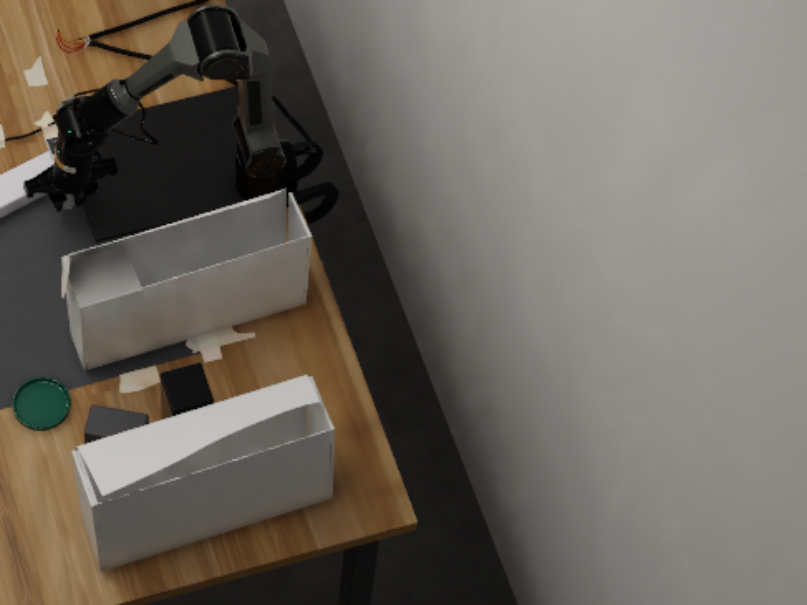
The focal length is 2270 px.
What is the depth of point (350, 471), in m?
3.311
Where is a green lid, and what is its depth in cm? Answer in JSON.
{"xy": [50, 401], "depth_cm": 335.5}
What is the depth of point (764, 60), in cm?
239.1
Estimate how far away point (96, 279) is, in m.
3.248
